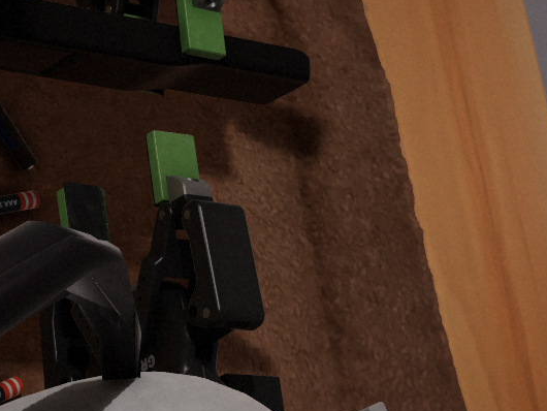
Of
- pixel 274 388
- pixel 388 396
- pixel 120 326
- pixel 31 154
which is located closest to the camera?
pixel 120 326

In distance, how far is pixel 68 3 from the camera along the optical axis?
4.610ft

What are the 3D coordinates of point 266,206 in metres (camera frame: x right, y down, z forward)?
(-0.004, 0.000, 1.450)

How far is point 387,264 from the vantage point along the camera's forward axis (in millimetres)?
1448

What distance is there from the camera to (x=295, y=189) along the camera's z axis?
1.463 metres

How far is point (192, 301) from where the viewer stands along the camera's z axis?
39.49 inches

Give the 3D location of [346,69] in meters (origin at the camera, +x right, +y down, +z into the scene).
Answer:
(0.048, -0.089, 1.489)

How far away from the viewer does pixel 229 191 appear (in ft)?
4.708

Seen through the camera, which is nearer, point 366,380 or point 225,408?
point 225,408

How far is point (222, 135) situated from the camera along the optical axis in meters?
1.448

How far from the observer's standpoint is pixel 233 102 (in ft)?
4.805

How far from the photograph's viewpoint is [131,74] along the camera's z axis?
1.113 metres

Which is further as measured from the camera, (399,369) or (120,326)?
(399,369)

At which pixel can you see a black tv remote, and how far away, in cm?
(111, 45), 108.3 cm

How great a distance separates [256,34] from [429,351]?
0.784 feet

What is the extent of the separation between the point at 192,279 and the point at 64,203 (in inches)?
3.68

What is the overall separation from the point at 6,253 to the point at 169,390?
8.5 cm

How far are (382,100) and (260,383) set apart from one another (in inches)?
18.03
